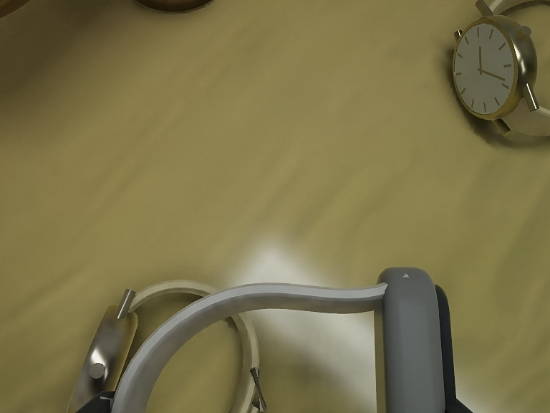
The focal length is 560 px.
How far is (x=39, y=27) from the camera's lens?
0.20 m

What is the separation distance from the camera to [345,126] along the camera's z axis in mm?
188

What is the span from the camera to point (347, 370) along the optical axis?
0.530ft

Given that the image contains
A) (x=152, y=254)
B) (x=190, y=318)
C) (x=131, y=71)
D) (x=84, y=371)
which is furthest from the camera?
(x=131, y=71)

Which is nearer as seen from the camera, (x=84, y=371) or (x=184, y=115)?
(x=84, y=371)

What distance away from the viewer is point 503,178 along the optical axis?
0.595 ft

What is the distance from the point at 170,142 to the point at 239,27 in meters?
0.05

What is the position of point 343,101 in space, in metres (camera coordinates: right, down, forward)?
(0.023, -0.036, 0.191)

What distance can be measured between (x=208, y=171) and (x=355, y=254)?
54mm

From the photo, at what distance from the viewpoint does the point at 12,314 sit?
0.17 meters

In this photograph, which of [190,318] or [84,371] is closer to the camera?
[190,318]

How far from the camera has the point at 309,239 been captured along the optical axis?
0.17 metres

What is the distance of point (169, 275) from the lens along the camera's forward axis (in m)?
0.17

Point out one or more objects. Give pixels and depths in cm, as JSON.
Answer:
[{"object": "grey band watch", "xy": [404, 373], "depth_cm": 9.4}, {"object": "light strap watch", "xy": [101, 358], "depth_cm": 13.2}, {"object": "cream band watch", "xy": [485, 77], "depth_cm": 17.4}]

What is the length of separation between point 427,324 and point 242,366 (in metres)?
0.08

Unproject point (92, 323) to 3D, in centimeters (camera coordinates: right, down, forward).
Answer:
(-5.5, 3.5, 16.6)

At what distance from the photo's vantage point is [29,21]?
0.20 m

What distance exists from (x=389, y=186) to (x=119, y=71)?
0.10 m
